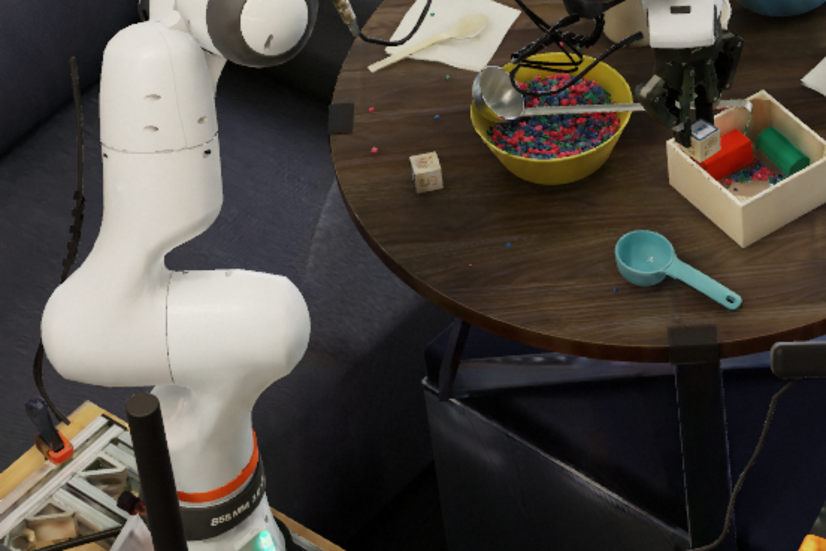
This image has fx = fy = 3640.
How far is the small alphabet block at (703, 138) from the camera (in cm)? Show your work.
Real size ≈ 3.9 cm
Endpoints: (692, 156), (713, 125)
Size in the image = √((713 − 692)² + (156 − 125)²) = 37 px
Depth = focal length × real size ÷ size in the image = 3640 × 3.9 ÷ 37 = 383.7 cm
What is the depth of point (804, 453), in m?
4.189
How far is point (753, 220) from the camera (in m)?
3.829
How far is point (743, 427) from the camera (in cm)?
422.6
